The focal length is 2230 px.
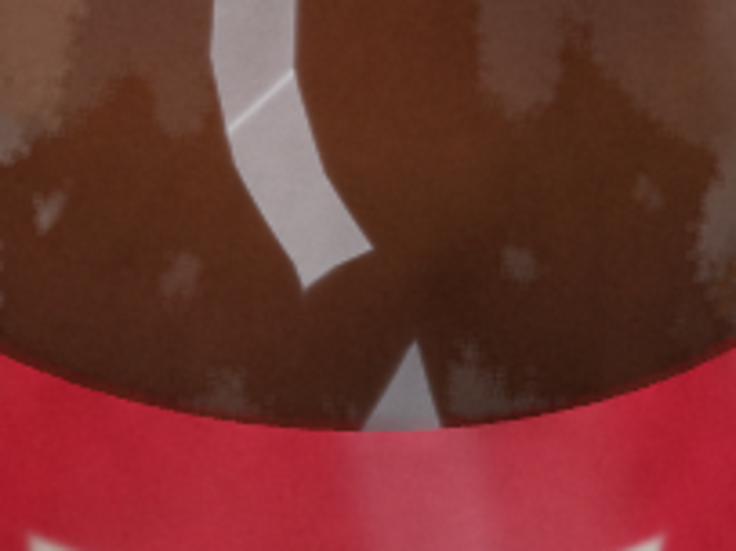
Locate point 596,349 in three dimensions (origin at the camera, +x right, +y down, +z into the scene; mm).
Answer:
(10, 3, 98)

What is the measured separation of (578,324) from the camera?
9.7cm

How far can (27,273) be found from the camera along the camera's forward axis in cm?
9.7

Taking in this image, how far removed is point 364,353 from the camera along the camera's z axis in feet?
0.31

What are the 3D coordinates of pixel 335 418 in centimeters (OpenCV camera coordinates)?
(-0.1, 0.6, 9.8)

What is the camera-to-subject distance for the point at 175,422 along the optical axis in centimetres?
9.8

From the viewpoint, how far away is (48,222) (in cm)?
9.4

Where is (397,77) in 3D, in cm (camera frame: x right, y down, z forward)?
(0.1, -0.8, 8.8)

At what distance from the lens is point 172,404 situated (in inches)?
3.87

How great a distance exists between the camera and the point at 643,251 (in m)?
0.10

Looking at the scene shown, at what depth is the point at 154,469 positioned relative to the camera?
0.330 ft

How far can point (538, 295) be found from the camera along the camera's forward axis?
95mm
